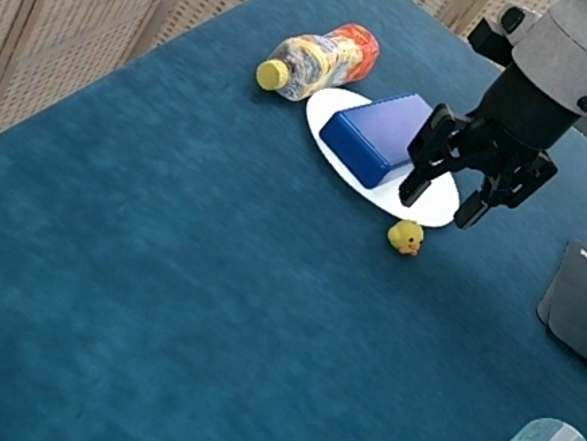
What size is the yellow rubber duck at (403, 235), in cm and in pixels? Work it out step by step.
Real size ≈ 3.4 cm
Endpoints: (388, 232), (422, 239)
Apparent size = √((422 - 388)² + (239 - 232)²) = 35 px
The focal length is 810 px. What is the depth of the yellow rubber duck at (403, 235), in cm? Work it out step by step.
Depth = focal length · real size / apparent size = 810 · 3.4 / 35 = 78.7 cm
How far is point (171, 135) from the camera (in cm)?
73.5
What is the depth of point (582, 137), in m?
1.348
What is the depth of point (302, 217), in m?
0.754
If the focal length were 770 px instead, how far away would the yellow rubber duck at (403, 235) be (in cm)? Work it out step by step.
Depth = focal length · real size / apparent size = 770 · 3.4 / 35 = 74.8 cm
